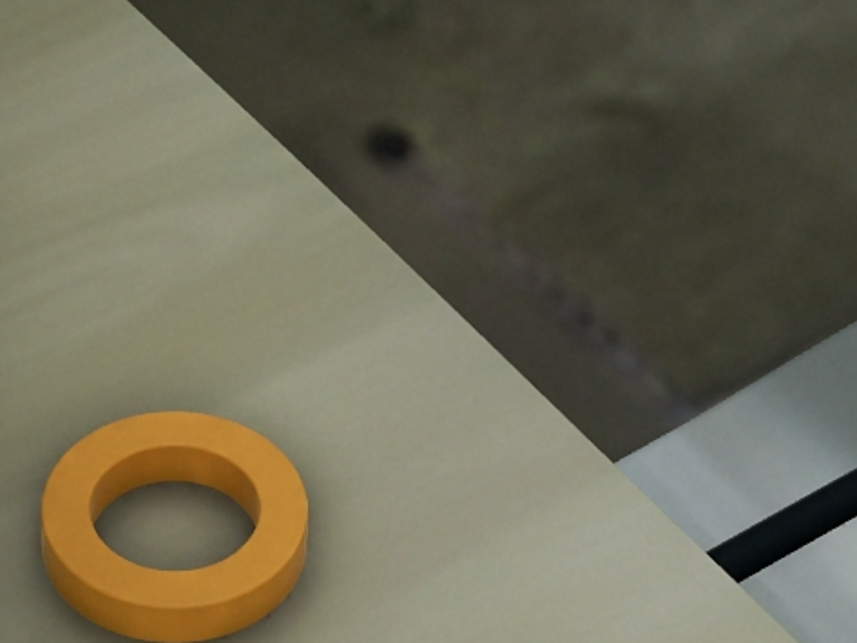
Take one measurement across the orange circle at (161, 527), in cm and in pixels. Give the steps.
Actual size ≈ 4.2 cm
Edge pixels: (42, 527), (307, 527)
Apparent size = 307 − 42 = 265 px
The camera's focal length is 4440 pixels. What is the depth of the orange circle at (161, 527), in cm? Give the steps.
Depth = focal length × actual size / apparent size = 4440 × 4.2 / 265 = 70.4 cm
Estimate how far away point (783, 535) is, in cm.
168.6
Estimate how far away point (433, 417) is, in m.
0.74
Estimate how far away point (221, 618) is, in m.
0.70
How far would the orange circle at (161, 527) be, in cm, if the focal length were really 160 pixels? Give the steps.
Depth = focal length × actual size / apparent size = 160 × 4.2 / 265 = 2.5 cm
